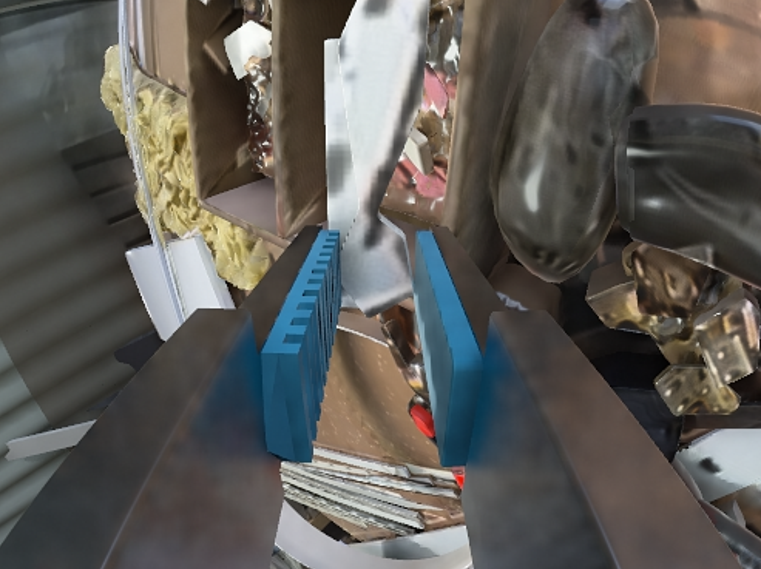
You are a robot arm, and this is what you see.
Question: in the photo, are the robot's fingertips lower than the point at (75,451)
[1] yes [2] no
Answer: [2] no

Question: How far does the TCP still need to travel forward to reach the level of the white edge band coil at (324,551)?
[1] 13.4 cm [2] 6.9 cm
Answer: [1] 13.4 cm

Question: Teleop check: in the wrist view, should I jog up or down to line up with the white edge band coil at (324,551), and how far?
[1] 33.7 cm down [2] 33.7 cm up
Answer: [1] 33.7 cm down

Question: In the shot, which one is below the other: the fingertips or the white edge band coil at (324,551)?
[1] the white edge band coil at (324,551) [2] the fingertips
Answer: [1] the white edge band coil at (324,551)

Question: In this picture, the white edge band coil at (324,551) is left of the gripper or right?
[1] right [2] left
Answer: [2] left

